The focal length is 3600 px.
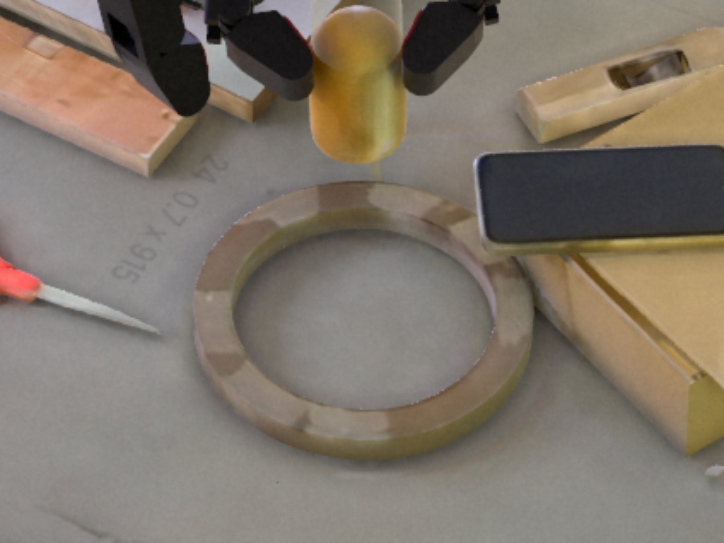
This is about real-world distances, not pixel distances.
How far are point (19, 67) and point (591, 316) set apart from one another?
0.435m

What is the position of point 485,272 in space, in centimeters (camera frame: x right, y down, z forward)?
(7.8, 0.1, 226.8)

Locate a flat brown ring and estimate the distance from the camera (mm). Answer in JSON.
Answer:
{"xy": [415, 207], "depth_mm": 2300}

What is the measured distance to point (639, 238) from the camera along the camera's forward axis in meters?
2.211

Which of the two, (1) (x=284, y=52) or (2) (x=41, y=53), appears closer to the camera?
(1) (x=284, y=52)

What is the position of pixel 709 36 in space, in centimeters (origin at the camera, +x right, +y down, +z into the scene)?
(23.1, -15.6, 240.0)

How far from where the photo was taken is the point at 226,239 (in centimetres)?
228.0

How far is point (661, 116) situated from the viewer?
90.07 inches

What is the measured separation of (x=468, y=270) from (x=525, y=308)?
0.062m

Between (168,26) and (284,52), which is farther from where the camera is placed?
(284,52)

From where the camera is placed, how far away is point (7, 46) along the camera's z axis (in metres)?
2.393

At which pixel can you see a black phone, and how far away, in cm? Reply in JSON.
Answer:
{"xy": [668, 197], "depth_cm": 223.3}

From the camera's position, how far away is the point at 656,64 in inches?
94.15

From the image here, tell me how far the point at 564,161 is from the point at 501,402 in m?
0.158

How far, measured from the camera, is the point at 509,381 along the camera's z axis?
87.18 inches

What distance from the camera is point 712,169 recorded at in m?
2.248

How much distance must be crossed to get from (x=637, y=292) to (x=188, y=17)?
398 mm

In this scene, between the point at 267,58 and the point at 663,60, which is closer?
the point at 267,58

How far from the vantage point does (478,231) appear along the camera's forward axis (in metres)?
2.287
